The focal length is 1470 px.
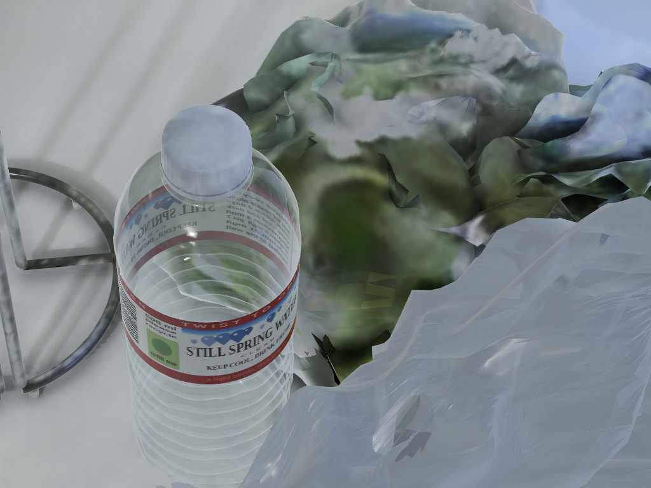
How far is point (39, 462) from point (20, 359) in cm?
4.6

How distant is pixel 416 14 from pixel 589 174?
0.389 ft

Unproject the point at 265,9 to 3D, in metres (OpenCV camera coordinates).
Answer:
(-0.031, -0.122, 0.764)

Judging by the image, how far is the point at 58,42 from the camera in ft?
2.435

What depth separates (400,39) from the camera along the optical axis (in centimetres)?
63.4

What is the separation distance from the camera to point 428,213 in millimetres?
587

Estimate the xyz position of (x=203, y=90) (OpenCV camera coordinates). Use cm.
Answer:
(-6.1, -7.6, 72.9)

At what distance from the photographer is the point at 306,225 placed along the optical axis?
0.576 meters

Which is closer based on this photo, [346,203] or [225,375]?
[225,375]

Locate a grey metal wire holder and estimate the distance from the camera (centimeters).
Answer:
(93, 340), 62.7 centimeters

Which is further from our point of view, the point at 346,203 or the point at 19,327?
the point at 19,327

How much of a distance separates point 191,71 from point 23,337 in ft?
0.563

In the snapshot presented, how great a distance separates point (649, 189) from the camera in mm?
607

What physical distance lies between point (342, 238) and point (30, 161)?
0.195 m

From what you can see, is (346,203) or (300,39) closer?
(346,203)

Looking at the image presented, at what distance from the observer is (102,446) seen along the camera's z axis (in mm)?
611

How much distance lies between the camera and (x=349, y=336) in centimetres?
58.3

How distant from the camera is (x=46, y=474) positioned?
60.2cm
